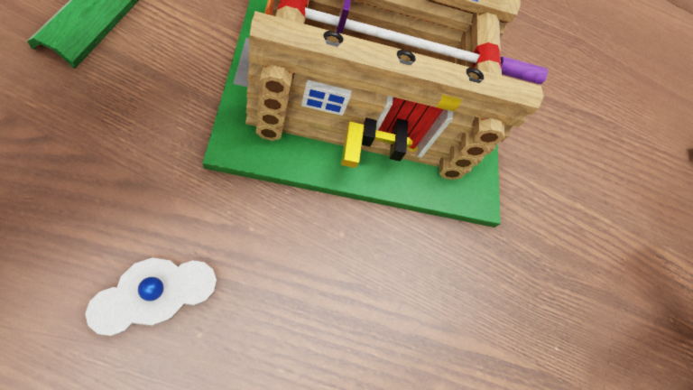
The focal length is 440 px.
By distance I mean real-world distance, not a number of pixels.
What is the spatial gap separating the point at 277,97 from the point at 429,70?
0.339 ft

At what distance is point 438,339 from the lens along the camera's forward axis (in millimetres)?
333

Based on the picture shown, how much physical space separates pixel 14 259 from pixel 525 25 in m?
0.528

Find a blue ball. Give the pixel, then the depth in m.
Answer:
(151,284), 0.284 m

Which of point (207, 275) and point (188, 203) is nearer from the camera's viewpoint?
point (207, 275)

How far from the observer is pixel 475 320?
1.136 feet

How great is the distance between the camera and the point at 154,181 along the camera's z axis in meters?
0.331

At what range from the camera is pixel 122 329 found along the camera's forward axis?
0.282 meters

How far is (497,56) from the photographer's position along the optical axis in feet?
1.110

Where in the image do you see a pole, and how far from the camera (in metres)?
(365, 27), 0.329 metres

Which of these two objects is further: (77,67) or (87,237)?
(77,67)

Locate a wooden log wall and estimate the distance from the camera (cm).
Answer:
(456, 92), 29.2 cm

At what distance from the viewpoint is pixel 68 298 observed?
0.287 metres

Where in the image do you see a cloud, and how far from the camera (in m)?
[194,289], 0.301 m

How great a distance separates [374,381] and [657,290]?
28.0 cm

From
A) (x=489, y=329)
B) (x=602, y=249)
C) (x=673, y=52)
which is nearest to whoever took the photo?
(x=489, y=329)

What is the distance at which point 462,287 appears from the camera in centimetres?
35.5

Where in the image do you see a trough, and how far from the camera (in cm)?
[71, 41], 34.4 cm

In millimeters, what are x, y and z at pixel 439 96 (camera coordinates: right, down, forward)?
(64, -68, 301)

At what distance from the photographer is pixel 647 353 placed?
37.0cm

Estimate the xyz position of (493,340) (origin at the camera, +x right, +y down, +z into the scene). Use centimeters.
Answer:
(11.5, 11.4, 34.3)

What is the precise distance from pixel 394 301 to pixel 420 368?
0.051 metres
